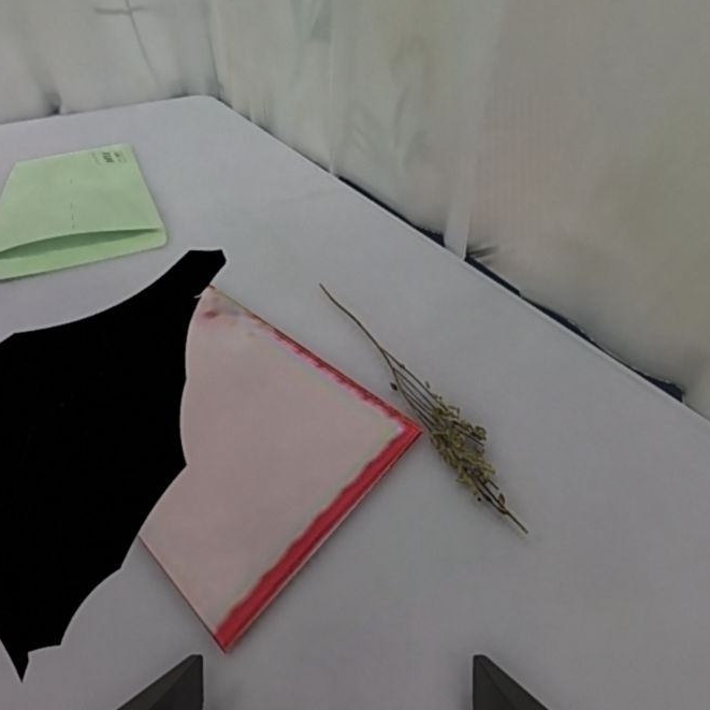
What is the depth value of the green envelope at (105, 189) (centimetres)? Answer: It's 33.1 cm away.
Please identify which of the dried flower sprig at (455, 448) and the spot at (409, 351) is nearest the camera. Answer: That's the dried flower sprig at (455, 448).
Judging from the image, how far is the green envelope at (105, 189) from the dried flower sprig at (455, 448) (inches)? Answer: That's roughly 13.7 in.
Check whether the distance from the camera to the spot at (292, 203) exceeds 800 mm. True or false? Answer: False
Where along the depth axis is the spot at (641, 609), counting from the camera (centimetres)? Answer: Its depth is about 13.4 cm.
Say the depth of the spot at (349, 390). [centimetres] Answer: The depth is 19.1 cm.
